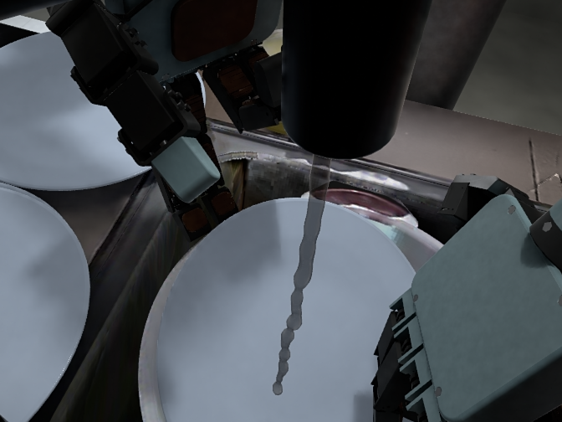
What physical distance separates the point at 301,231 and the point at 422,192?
0.144 metres

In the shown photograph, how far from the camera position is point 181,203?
37.3 centimetres

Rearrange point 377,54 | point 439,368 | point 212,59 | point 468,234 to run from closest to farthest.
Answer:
point 377,54, point 439,368, point 468,234, point 212,59

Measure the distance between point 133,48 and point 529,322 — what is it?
0.723 feet

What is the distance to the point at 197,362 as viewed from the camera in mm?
350

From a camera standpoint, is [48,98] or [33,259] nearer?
[33,259]

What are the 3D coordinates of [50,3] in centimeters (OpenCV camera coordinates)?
(-4.1, -3.7, 8.5)

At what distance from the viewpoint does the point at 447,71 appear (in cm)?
58.5

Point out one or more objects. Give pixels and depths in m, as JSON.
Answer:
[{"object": "black tap spout", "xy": [362, 49], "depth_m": 0.112}]

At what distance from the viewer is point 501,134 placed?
550 mm

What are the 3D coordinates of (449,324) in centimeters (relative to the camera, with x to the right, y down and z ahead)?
(9.4, 6.3, 27.7)

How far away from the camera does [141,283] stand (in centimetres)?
40.9

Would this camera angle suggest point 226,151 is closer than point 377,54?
No

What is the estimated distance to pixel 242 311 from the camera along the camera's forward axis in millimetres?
383

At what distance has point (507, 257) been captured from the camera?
0.259 metres

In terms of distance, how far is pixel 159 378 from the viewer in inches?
12.98

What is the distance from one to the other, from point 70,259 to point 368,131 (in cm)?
29.3

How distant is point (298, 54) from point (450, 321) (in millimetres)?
207
